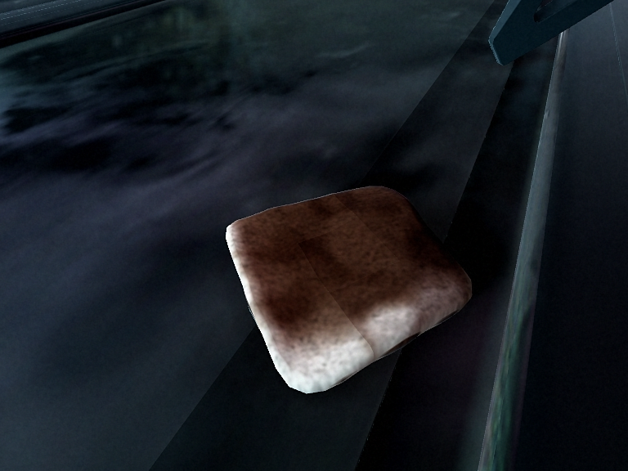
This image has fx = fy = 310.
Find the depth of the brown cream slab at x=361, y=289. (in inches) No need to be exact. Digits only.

5

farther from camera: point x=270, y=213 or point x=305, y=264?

point x=270, y=213

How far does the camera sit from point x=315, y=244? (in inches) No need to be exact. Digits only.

6

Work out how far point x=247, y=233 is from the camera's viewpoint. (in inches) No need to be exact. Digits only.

6

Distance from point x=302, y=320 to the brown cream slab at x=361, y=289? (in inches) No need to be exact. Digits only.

1

